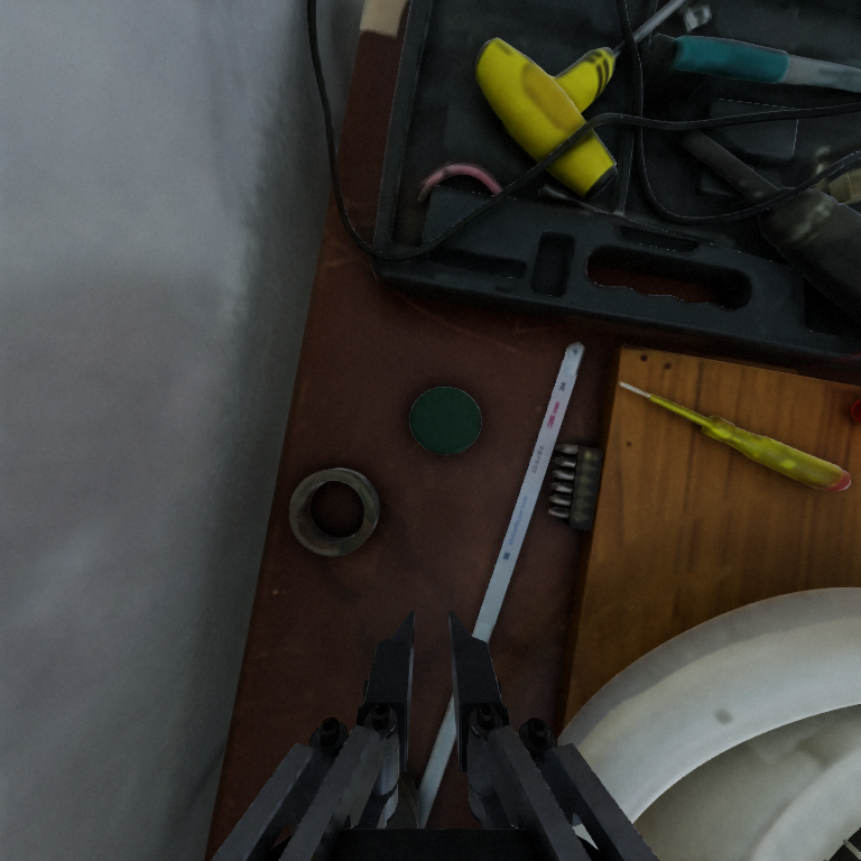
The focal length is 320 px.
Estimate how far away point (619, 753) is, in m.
0.119
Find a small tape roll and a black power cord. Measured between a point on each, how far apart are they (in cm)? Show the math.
Small tape roll: pixel (299, 517), depth ≈ 17.8 cm
Black power cord: pixel (629, 120), depth ≈ 17.5 cm
Difference in the image plane ≈ 28.6 cm
Depth difference = 17.8 - 17.5 = 0.3 cm
Straight-line distance = √(difference in the image plane² + depth difference²) = √(28.6² + 0.3²) = 28.6 cm
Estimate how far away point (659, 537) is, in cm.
18.4
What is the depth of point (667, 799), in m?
0.133
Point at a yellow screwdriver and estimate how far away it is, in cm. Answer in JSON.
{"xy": [799, 470], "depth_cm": 17.4}
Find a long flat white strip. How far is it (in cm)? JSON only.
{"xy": [558, 409], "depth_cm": 19.6}
